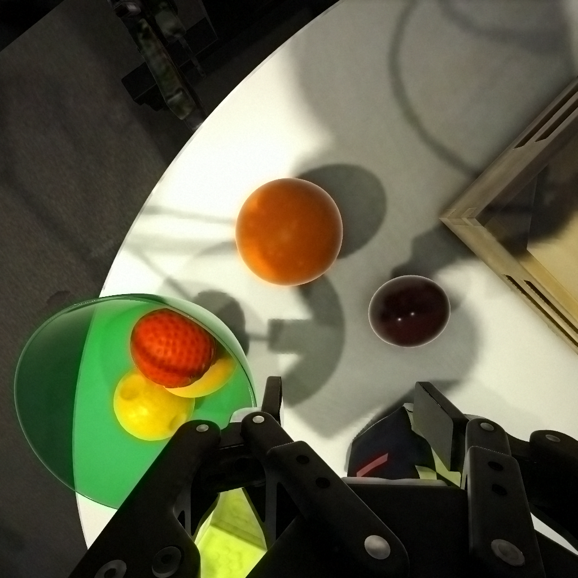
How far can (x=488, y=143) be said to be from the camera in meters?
0.232

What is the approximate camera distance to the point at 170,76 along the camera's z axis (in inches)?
9.04

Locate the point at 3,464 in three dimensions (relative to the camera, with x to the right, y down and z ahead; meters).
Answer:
(-1.095, 0.675, 1.210)

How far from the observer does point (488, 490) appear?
0.076 metres

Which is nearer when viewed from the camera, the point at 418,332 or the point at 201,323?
the point at 201,323

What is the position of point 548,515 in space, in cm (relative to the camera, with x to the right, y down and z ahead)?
(8.4, 7.3, 10.1)

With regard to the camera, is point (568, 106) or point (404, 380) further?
point (404, 380)

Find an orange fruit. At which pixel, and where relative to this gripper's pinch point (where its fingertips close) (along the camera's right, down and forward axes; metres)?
[310, 226], offset (-0.017, -0.088, 0.017)

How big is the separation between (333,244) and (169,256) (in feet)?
0.461

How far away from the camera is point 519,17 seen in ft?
0.703

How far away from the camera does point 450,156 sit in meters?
0.235

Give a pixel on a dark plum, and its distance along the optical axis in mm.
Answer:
[401,313], 212 mm

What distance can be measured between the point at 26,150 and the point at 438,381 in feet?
4.115

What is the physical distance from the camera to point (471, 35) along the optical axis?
21.7cm

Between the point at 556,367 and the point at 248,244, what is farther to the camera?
the point at 556,367

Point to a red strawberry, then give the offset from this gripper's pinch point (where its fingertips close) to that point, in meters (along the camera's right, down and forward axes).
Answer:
(193, 349), offset (-0.083, -0.019, 0.013)

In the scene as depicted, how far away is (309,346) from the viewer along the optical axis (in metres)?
0.272

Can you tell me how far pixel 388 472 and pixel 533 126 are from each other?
0.856 ft

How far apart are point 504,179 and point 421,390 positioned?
0.479 ft

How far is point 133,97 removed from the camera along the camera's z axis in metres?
0.795
